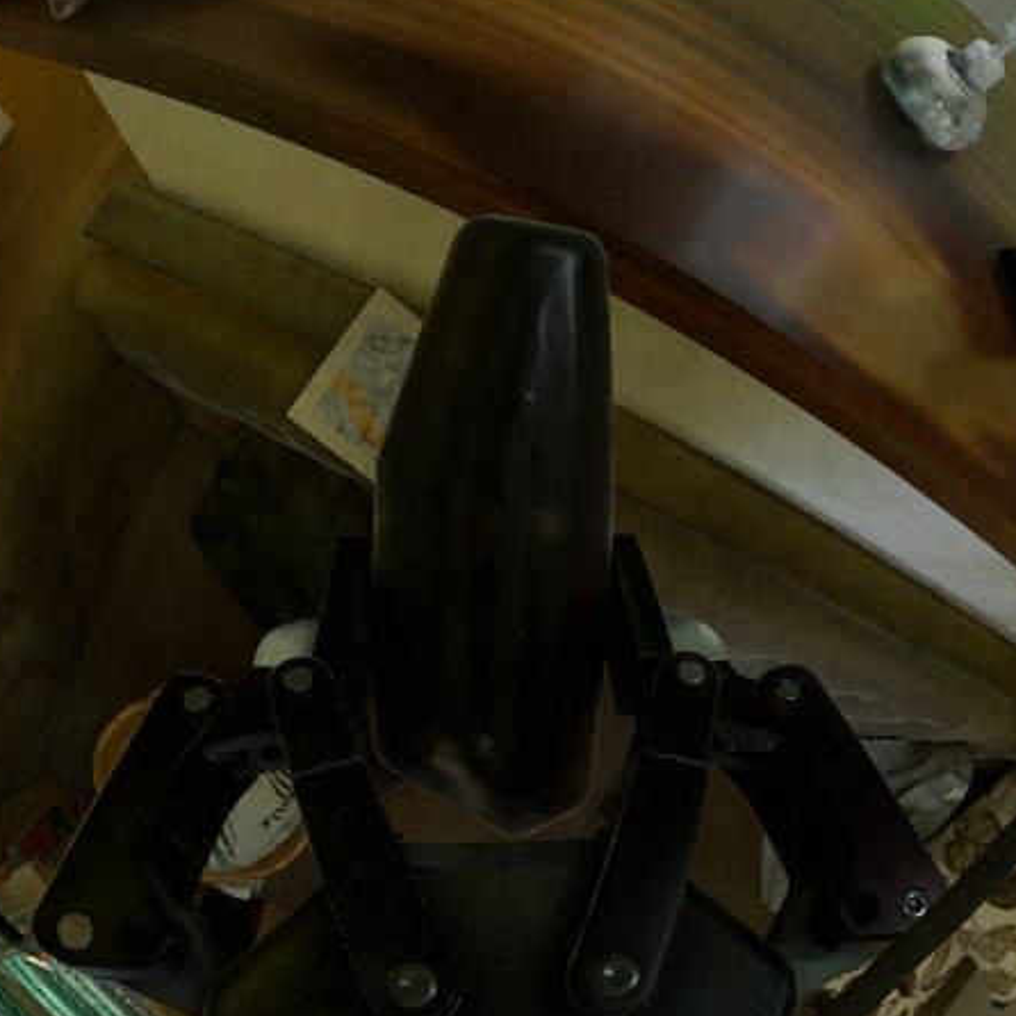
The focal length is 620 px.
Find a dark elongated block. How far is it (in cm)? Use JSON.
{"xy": [531, 632], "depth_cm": 11.6}
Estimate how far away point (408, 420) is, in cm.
12.6
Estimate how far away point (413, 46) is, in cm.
22.8
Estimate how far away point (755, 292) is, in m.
0.231
